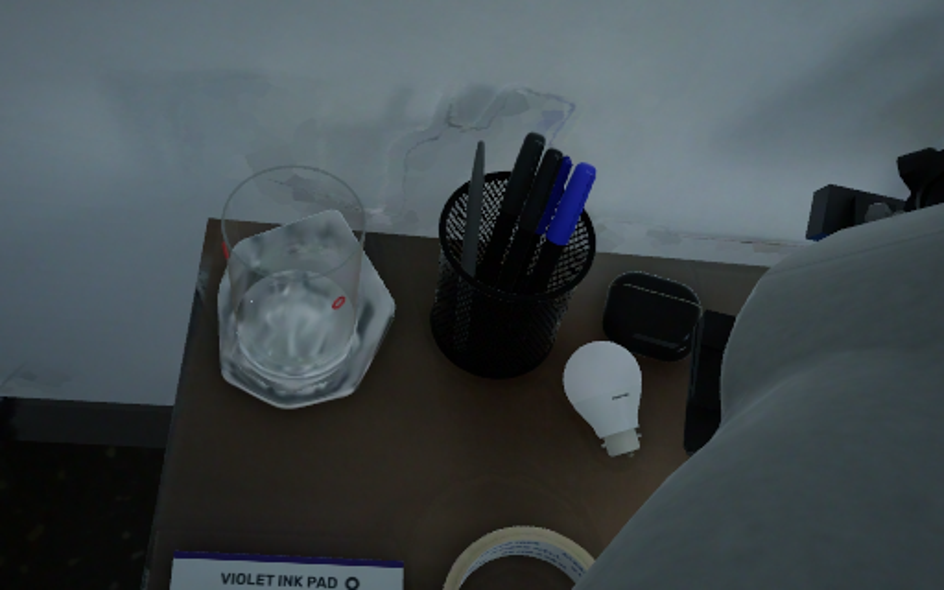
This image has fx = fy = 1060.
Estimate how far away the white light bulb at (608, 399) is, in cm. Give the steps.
True size: about 4.1 cm
Edges: (567, 399), (639, 399)
Size in the image = 639 - 567 = 72 px
Distance from the camera = focal length * true size / size in the image = 1060 * 4.1 / 72 = 60.4 cm
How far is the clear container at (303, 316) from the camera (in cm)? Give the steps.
True size: about 6.6 cm
Edges: (228, 275), (359, 275)
Size in the image = 359 - 228 = 131 px
Distance from the camera = focal length * true size / size in the image = 1060 * 6.6 / 131 = 53.4 cm
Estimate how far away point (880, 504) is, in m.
0.17
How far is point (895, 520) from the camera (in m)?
0.17
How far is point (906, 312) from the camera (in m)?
0.24
